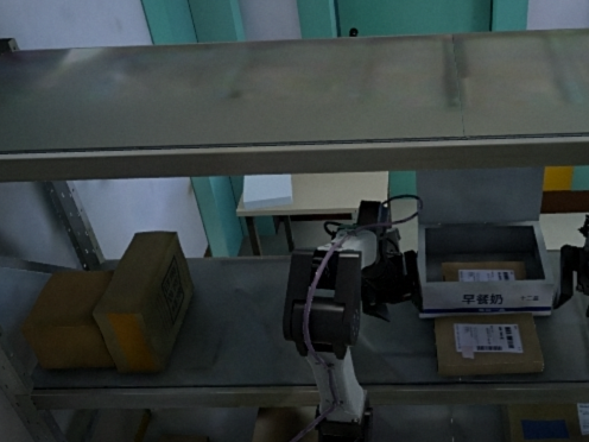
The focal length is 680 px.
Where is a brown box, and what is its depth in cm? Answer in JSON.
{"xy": [160, 286], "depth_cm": 133.9}
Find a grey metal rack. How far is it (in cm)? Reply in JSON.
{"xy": [362, 89], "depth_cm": 109.2}
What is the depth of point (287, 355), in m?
1.359
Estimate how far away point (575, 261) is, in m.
1.267
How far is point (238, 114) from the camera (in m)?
1.046
